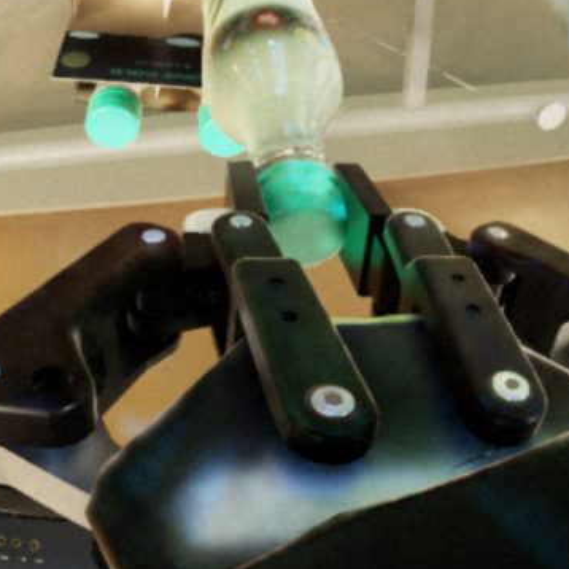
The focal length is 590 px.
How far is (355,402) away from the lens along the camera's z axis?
7.3cm

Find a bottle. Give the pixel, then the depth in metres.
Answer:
(259,96), 0.171 metres

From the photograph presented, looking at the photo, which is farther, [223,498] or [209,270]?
[209,270]

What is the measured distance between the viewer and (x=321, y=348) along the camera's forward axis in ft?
0.267

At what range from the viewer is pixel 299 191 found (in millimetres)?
146

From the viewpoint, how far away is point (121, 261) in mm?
104

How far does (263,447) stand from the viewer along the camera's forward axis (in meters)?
0.073

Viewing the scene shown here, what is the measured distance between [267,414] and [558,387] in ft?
0.149

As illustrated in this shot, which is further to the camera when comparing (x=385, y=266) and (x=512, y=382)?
(x=385, y=266)

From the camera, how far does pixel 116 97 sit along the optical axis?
251mm

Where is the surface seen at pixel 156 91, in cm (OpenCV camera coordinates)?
(-7.3, -11.0, 31.9)

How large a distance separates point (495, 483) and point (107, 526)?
44 mm

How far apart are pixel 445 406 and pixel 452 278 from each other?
0.027m

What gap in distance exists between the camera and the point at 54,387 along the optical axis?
3.12 inches

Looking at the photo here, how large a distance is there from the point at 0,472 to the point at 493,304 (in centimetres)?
8.0

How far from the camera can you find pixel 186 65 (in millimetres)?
256

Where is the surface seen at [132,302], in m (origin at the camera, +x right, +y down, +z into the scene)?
(-0.032, 0.004, 0.121)

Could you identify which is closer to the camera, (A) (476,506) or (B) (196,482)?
(A) (476,506)
